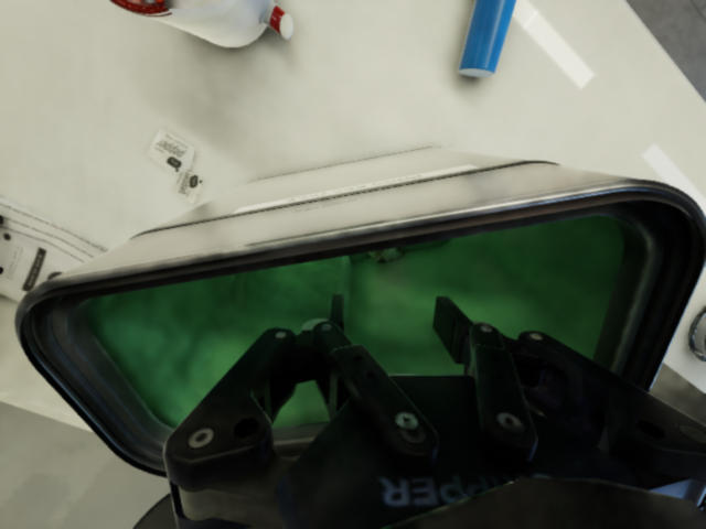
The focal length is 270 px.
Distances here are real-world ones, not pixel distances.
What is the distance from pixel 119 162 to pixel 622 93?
48.3 centimetres

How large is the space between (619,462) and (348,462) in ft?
0.216

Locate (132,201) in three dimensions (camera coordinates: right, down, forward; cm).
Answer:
(-23.5, -6.8, 29.3)

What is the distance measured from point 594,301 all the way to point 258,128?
28.4 centimetres

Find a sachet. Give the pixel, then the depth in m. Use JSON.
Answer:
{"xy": [164, 148], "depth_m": 0.268}

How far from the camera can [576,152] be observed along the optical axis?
0.271 m

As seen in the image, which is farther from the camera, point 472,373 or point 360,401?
point 472,373

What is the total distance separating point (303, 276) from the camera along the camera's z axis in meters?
0.262

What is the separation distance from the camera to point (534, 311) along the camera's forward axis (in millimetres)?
170

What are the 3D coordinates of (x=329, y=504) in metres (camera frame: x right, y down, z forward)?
(-0.005, 0.048, 0.054)

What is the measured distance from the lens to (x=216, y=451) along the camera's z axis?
62 millimetres

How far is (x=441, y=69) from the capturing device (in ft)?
0.792

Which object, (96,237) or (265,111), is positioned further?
(96,237)

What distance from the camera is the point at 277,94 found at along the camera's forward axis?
25.0 centimetres

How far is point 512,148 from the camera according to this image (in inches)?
10.60

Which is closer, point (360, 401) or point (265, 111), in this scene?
point (360, 401)

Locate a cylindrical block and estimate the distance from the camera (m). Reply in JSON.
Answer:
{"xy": [487, 45], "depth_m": 0.210}

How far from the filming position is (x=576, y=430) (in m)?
0.096

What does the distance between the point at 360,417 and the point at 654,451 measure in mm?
73
